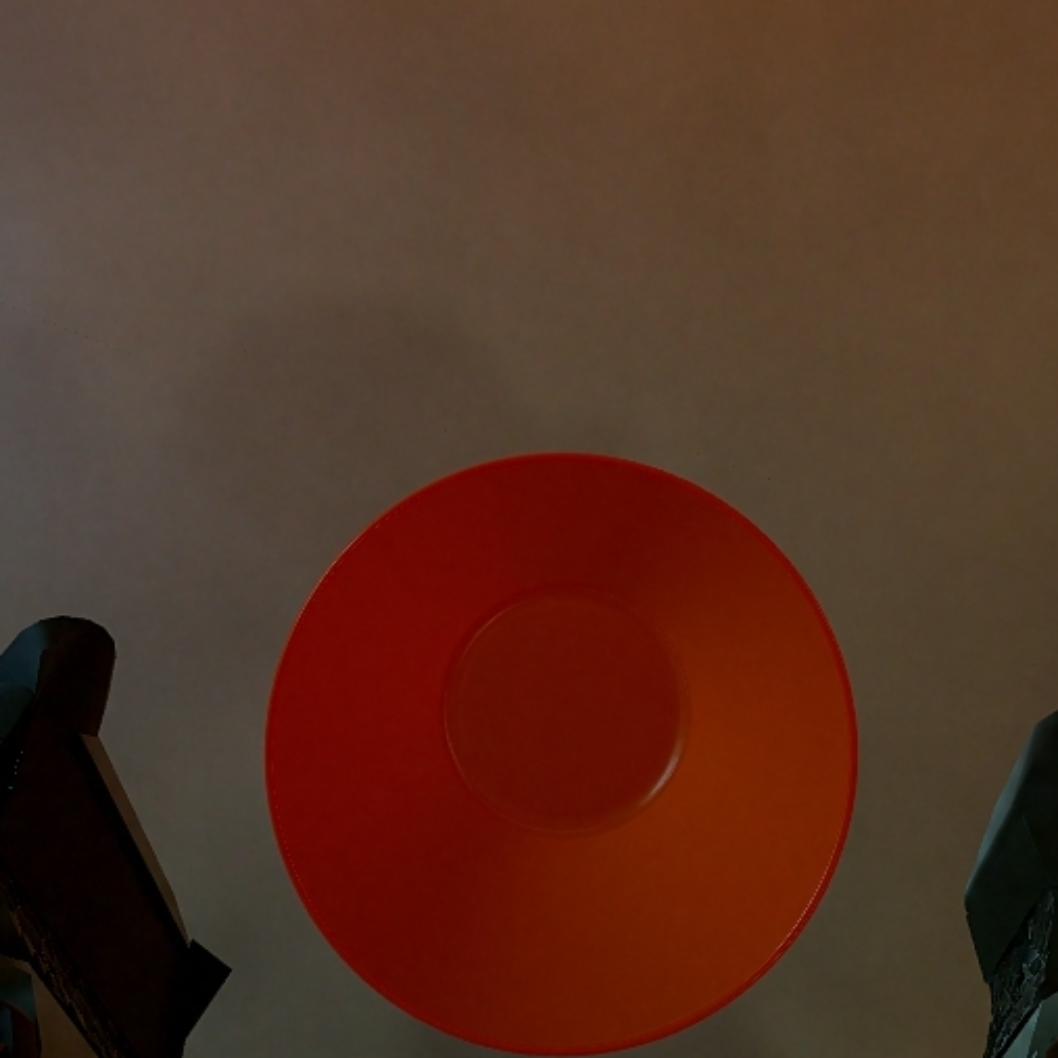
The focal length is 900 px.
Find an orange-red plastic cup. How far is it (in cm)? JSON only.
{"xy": [652, 827], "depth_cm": 18.5}
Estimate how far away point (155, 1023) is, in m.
0.107
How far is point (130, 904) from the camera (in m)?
0.103
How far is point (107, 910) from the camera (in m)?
0.097
